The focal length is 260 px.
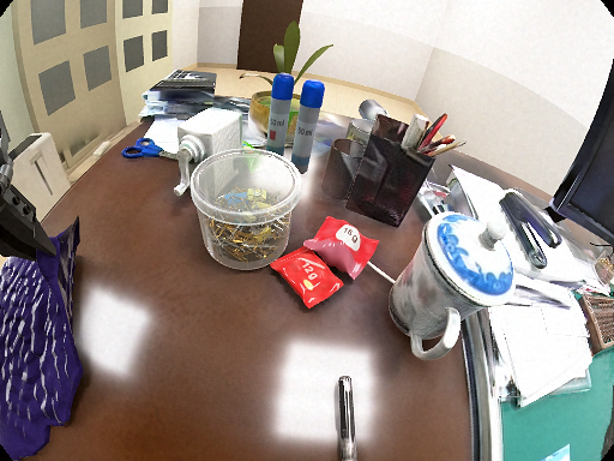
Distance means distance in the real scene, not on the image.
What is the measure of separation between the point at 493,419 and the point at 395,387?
0.11 m

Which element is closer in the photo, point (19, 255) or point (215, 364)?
point (19, 255)

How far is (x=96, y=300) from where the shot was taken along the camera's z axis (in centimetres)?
18.2

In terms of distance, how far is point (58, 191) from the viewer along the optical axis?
1.05 meters

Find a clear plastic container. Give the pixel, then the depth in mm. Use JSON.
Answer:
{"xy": [254, 175], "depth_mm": 217}

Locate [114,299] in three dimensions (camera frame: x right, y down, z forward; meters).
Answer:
(-0.181, 0.065, 0.188)

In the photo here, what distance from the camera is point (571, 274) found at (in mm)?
221

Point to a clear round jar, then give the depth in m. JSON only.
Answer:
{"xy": [270, 241], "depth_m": 0.220}

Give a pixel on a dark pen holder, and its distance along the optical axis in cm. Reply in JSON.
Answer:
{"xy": [386, 169], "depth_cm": 27.1}

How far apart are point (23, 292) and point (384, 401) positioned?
379mm

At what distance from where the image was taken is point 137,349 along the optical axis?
0.543 feet

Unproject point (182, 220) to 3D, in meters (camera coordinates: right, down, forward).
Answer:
(-0.141, -0.012, 0.269)

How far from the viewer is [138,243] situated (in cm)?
23.6

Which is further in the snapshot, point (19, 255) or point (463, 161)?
point (463, 161)

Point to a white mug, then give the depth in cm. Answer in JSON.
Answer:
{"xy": [423, 304], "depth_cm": 17.5}

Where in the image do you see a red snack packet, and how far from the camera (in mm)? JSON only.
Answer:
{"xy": [305, 267], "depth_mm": 236}

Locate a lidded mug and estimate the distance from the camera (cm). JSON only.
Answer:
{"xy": [465, 268], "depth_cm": 14.2}

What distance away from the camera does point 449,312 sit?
150 mm

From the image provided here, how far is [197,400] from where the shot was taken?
15.2cm

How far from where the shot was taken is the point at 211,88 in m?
0.42

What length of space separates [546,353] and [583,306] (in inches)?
7.22

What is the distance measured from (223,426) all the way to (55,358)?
15.5cm

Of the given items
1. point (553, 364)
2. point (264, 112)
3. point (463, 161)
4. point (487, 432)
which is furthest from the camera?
point (463, 161)
